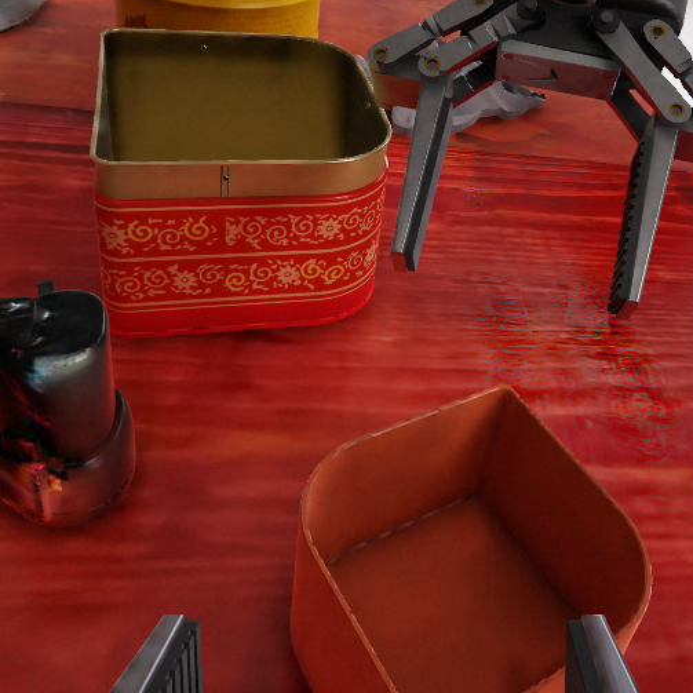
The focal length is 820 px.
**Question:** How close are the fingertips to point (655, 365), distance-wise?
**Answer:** Approx. 27.4 centimeters.

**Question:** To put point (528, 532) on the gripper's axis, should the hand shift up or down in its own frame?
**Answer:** Down.

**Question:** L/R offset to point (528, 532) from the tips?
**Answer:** 4.4 centimeters right.

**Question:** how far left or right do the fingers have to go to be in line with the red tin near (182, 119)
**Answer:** 13.6 centimeters left.

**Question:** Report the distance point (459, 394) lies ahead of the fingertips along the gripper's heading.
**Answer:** Approx. 20.8 centimeters.

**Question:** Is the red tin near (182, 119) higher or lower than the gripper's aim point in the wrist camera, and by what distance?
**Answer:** 11.4 centimeters up.

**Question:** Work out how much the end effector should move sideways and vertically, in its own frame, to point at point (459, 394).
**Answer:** 2.0 centimeters right; 1.4 centimeters down.

